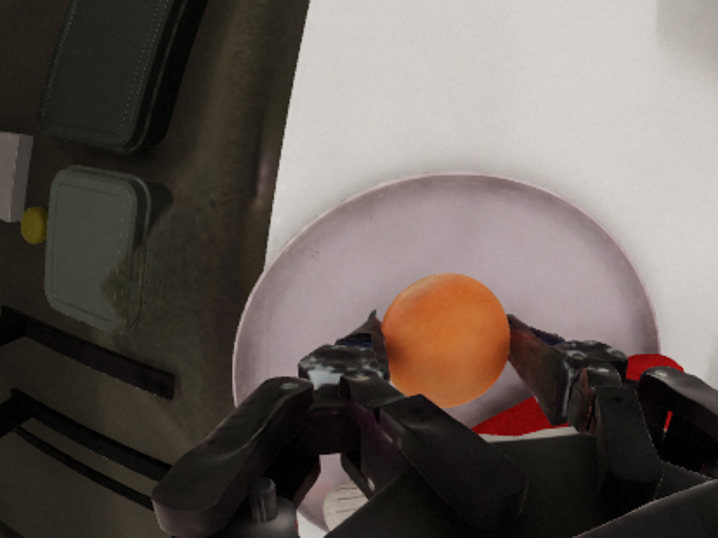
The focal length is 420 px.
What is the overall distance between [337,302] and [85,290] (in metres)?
0.763

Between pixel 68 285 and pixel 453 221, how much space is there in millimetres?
869

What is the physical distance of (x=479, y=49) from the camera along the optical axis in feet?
0.703

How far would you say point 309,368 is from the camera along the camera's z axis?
122 millimetres

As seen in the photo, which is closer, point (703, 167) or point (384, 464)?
point (384, 464)

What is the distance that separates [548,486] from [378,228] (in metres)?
0.182

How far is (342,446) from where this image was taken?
10.4 centimetres

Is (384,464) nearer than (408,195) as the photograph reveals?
Yes

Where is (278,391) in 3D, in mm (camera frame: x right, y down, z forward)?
(-20, 31, 102)

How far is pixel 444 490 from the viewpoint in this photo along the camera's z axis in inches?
2.44

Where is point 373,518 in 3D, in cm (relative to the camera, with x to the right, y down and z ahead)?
(0.3, 4.0, 6.0)

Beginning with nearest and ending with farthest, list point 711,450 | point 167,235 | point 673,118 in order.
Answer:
point 711,450
point 673,118
point 167,235

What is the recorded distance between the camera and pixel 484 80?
217mm

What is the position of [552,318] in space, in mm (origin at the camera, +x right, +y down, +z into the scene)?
(114, 28, 231)

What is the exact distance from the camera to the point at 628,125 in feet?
0.687

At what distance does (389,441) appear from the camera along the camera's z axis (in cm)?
8.4

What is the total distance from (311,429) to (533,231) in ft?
0.580

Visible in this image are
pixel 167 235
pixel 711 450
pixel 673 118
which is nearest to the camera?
pixel 711 450

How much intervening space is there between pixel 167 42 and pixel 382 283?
28.68 inches

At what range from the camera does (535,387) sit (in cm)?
14.2

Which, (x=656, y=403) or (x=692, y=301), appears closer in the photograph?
(x=656, y=403)

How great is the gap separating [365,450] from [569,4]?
262 mm

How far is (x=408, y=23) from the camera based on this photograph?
0.711ft
